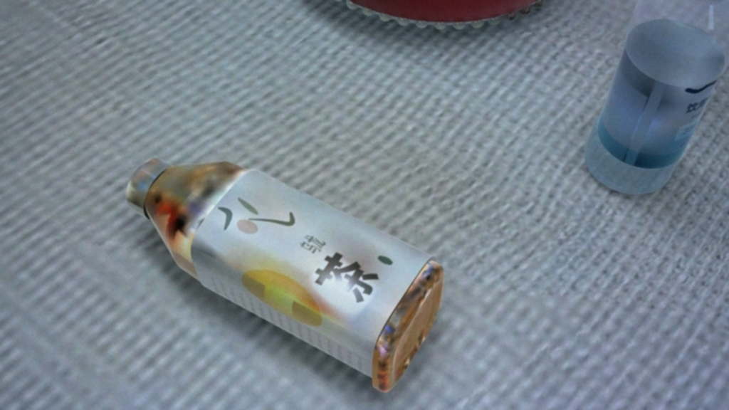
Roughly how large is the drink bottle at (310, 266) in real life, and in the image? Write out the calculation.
Physical size: about 16.2 cm
Edge pixels: (159, 176), (427, 335)
Apparent size = sqrt((427 - 159)^2 + (335 - 176)^2) = 312 px
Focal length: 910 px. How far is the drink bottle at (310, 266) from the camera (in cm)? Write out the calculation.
Distance = focal length * physical size / apparent size = 910 * 16.2 / 312 = 47.2 cm
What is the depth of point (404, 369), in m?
0.462
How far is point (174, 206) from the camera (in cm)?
46.2
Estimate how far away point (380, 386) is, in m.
0.443
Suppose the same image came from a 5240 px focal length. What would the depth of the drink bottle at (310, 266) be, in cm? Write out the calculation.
Distance = focal length * physical size / apparent size = 5240 * 16.2 / 312 = 272.1 cm
